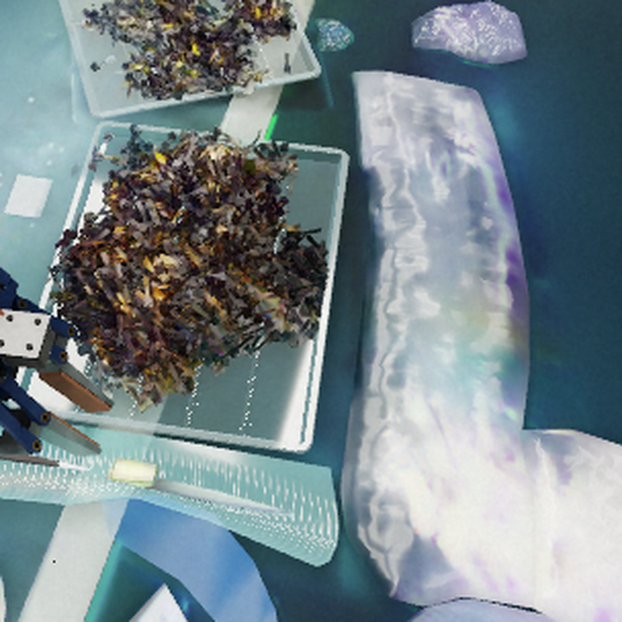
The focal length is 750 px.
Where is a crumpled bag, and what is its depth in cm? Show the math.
Pixel: (502, 37)
Opposite edges: (409, 31), (521, 31)
Apparent size = 521 − 409 = 112 px
True size ≈ 12.2 cm
Depth = focal length × true size / apparent size = 750 × 12.2 / 112 = 81.7 cm
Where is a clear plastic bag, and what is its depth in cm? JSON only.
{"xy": [471, 457], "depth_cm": 60.8}
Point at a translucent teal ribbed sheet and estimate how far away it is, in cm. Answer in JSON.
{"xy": [219, 467], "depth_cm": 60.1}
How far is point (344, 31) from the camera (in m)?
0.814
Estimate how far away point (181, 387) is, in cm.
61.7
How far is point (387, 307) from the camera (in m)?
0.665
